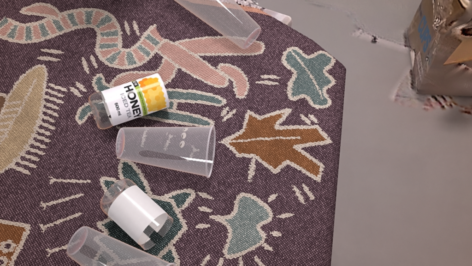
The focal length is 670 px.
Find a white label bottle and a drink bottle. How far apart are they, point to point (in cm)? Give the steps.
White label bottle: at (139, 213), depth ≈ 93.5 cm
Drink bottle: at (126, 95), depth ≈ 102.9 cm
Gap in the image plane ≈ 17.4 cm
Depth gap = 102.9 - 93.5 = 9.4 cm
Straight-line distance = √(gap in the image plane² + depth gap²) = √(17.4² + 9.4²) = 19.8 cm
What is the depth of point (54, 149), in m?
1.040
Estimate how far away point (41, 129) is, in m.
1.056
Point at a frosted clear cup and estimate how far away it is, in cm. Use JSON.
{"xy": [225, 15], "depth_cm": 112.1}
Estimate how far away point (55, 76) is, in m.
1.104
